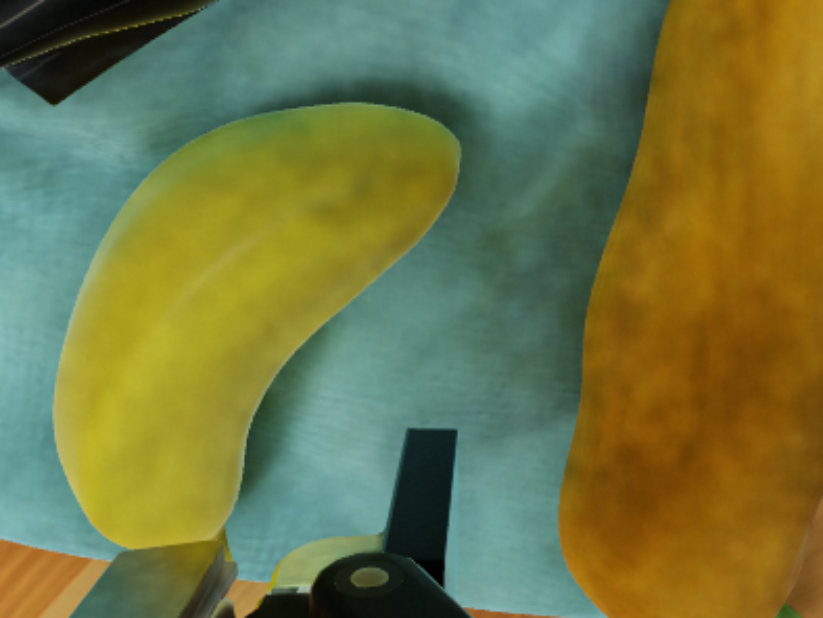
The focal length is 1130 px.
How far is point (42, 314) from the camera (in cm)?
17.1
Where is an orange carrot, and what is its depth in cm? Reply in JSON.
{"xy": [748, 460], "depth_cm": 13.9}
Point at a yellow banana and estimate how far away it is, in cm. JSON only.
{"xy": [278, 207], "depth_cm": 13.2}
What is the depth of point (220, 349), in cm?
13.7
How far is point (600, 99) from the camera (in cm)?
14.8
